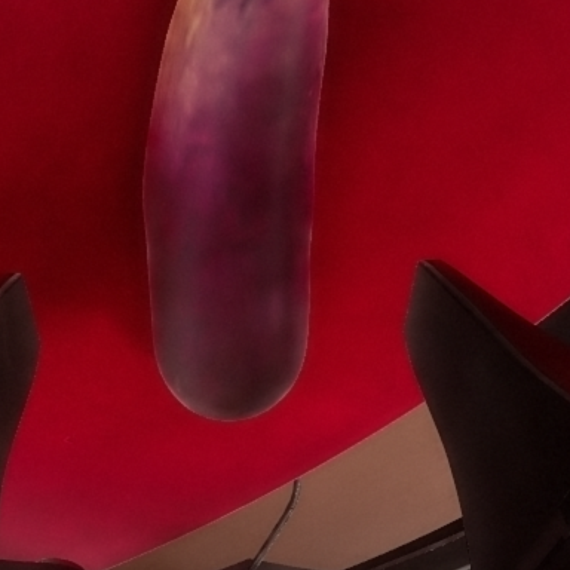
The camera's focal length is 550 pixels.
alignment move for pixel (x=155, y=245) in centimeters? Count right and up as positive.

-1.5, +1.0

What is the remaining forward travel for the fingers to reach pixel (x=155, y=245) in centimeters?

0.9

